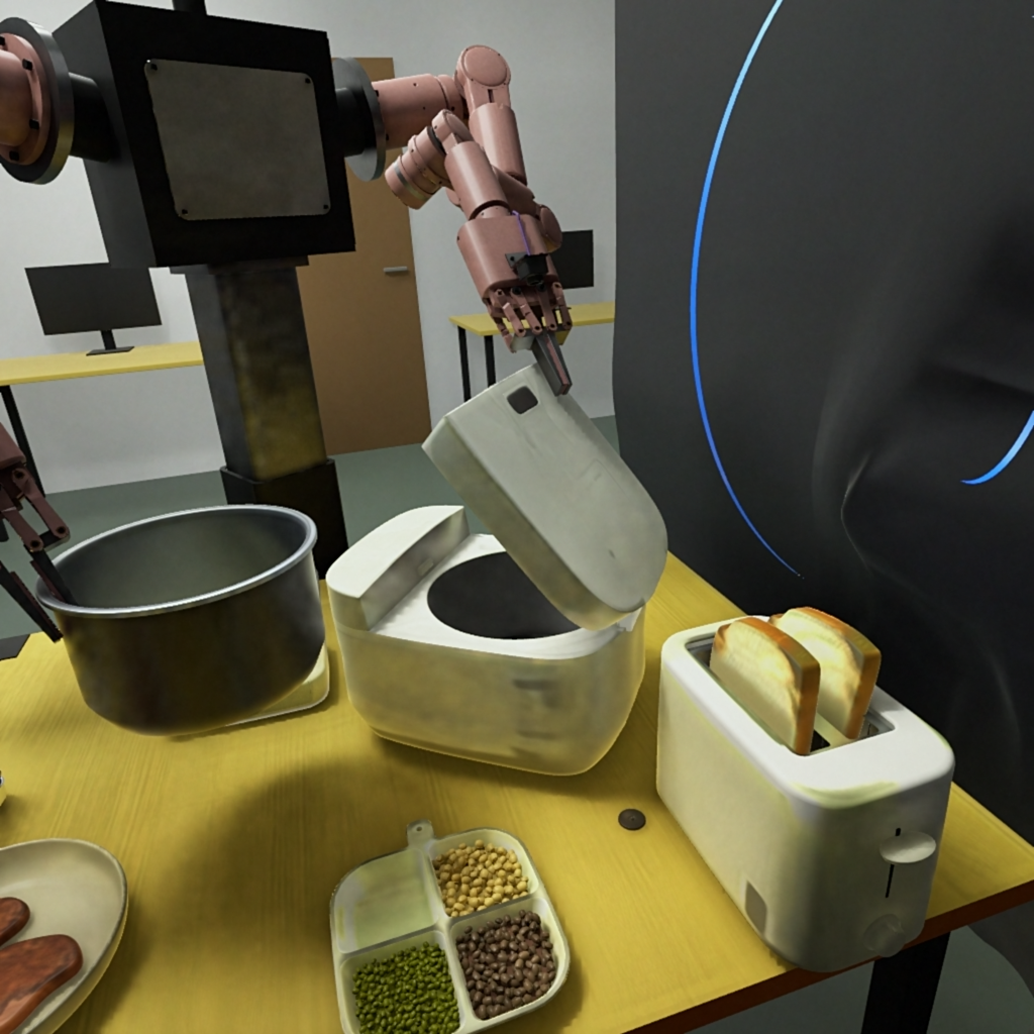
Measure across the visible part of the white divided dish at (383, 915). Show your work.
Real size ~ 17.3 cm
Edge pixels: (330, 926), (561, 926)
Size in pixels = 561 - 330 = 231 px
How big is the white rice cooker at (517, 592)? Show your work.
Real size ~ 36.0 cm
Edge pixels: (405, 744), (619, 457)
Size in pixels = sqrt((619 - 405)**2 + (744 - 457)**2) = 358 px
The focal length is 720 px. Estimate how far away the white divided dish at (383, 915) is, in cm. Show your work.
Depth = focal length * real size / size in pixels = 720 * 17.3 / 231 = 53.9 cm
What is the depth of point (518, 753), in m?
0.678
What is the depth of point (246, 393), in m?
1.036
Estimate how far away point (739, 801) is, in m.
0.517
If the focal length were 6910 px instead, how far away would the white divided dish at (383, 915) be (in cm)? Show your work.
Depth = focal length * real size / size in pixels = 6910 * 17.3 / 231 = 517.5 cm
